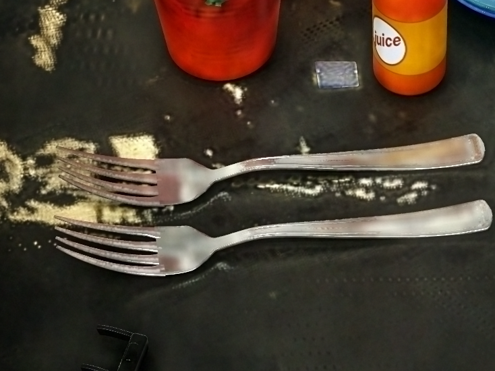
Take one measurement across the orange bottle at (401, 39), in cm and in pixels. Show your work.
Actual size: about 3.2 cm
Edge pixels: (373, 39), (446, 39)
Size in pixels = 446 - 373 = 73 px
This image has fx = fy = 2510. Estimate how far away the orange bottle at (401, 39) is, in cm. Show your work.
Distance = focal length * actual size / size in pixels = 2510 * 3.2 / 73 = 110.0 cm
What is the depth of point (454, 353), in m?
1.04
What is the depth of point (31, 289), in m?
1.06
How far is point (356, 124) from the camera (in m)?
1.11
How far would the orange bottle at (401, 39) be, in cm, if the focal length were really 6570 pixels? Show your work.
Distance = focal length * actual size / size in pixels = 6570 * 3.2 / 73 = 288.0 cm
